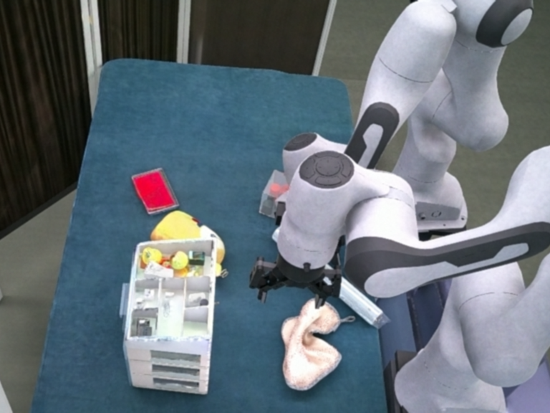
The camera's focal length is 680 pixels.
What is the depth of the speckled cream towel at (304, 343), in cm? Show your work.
Actual size ≈ 13.2 cm
Endpoints: (281, 335), (341, 356)
Size in the image = √((341 − 281)² + (356 − 335)²) = 64 px
Depth = focal length × actual size ÷ size in the image = 680 × 13.2 ÷ 64 = 140.2 cm
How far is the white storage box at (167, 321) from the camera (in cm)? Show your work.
Actual size ≈ 29.9 cm
Endpoints: (160, 389), (176, 239)
Size in the image = √((176 − 160)² + (389 − 239)²) = 151 px
Depth = focal length × actual size ÷ size in the image = 680 × 29.9 ÷ 151 = 134.6 cm
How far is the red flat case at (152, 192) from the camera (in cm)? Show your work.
Actual size ≈ 8.3 cm
Endpoints: (140, 198), (170, 185)
Size in the image = √((170 − 140)² + (198 − 185)²) = 33 px
Depth = focal length × actual size ÷ size in the image = 680 × 8.3 ÷ 33 = 171.0 cm
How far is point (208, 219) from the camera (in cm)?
162.9
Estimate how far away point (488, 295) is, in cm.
109.2
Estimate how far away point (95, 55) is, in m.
1.930
